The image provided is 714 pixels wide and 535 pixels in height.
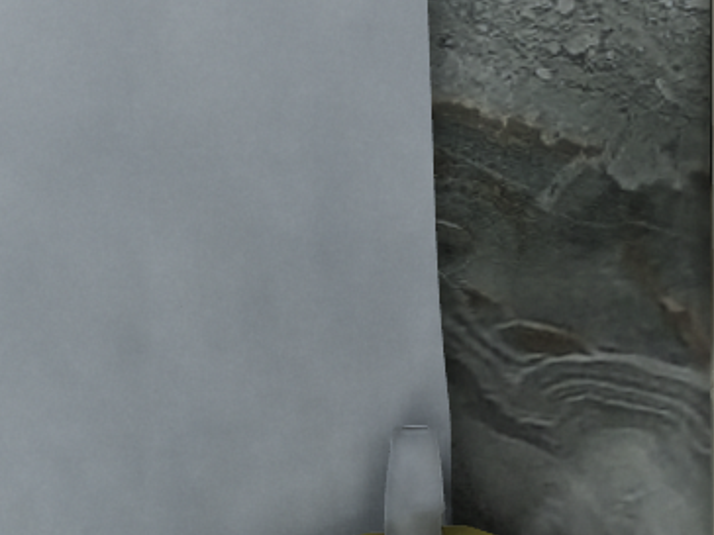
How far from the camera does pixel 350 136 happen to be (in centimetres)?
9.9

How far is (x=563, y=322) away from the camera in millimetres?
93

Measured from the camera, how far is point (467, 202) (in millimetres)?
98

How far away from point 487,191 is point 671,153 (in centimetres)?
3.4

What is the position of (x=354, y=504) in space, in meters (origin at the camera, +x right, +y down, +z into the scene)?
(0.000, 0.043, 0.090)

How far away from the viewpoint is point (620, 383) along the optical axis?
9.0 cm

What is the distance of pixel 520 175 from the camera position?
98mm

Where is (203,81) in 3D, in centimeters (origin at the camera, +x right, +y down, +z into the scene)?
(-2.7, -3.2, 10.4)

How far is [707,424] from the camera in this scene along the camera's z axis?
0.087 m

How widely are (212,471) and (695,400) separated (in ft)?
0.289

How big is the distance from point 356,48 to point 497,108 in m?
0.028

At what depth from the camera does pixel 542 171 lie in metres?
0.098

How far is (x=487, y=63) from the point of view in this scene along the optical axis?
10.2 cm

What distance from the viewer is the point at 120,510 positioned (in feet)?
0.309

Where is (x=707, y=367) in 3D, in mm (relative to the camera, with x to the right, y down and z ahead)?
(64, 19, 88)
